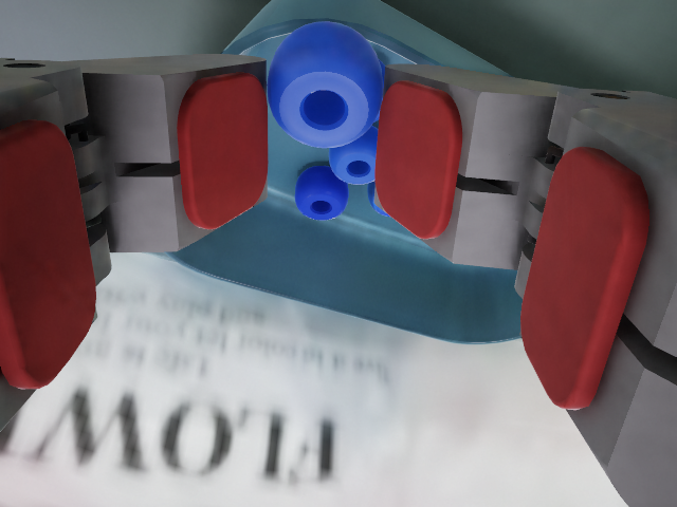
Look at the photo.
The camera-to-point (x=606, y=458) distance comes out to 5.8 cm.
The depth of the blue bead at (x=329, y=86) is 11.8 cm.
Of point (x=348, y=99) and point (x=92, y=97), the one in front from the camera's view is point (x=92, y=97).
